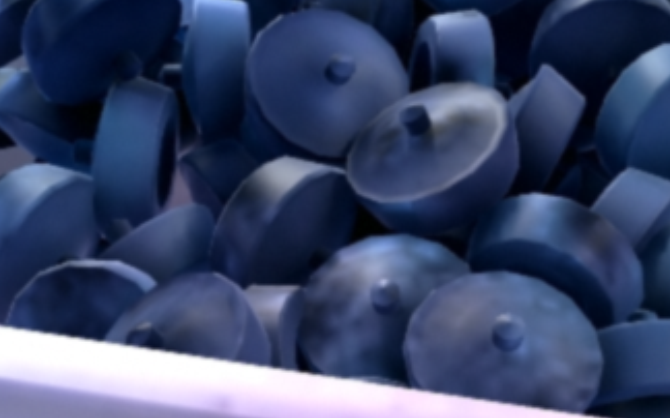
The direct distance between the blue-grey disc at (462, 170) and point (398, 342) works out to 3.0cm.
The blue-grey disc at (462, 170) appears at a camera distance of 31.6cm.
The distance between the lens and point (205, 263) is 33.5cm.
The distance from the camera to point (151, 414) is 24.0cm.
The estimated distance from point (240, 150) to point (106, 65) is 2.7cm.
